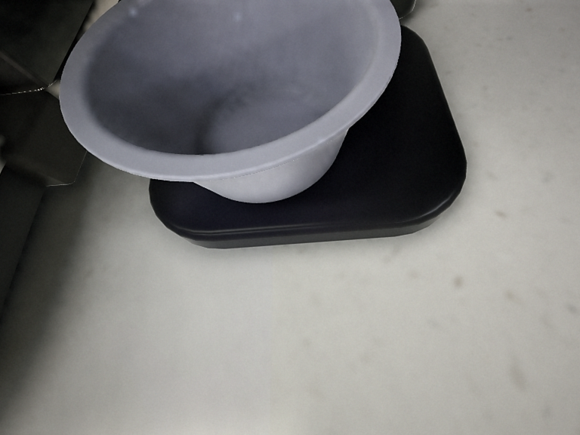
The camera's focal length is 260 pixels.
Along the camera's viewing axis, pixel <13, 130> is 10 centimeters out.
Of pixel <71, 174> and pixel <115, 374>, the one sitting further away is pixel <71, 174>.
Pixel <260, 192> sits 7 centimeters from the camera.
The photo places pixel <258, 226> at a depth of 8 centimeters.
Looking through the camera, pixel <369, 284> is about 8 centimeters away.
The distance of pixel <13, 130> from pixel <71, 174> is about 2 centimeters.
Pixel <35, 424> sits 9 centimeters from the camera.
